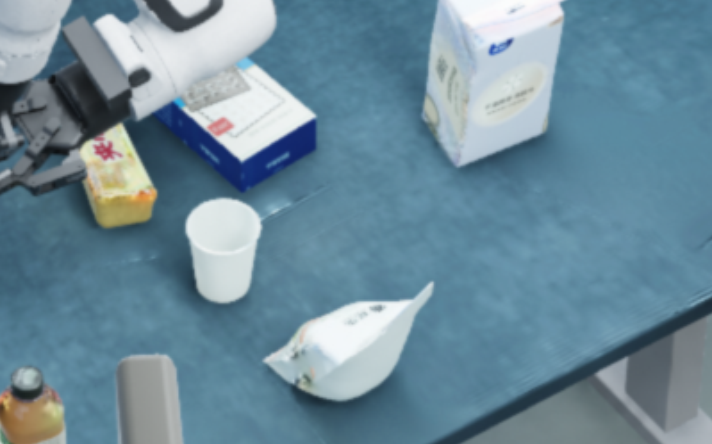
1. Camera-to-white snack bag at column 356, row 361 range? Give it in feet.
15.2
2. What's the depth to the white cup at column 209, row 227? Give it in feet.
15.8
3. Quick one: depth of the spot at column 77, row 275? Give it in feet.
15.8
